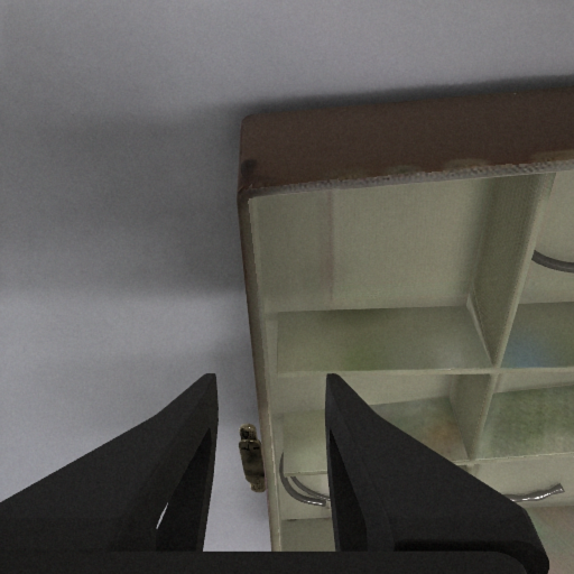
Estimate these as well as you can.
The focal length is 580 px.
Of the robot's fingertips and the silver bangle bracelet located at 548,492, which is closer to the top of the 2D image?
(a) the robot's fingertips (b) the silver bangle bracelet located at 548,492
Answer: a
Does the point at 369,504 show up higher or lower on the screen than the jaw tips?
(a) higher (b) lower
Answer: b
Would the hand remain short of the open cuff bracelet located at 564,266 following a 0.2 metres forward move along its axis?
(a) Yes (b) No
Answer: b
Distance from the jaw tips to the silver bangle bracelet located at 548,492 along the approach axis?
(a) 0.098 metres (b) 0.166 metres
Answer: a
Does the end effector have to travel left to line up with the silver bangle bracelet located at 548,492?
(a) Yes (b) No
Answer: b
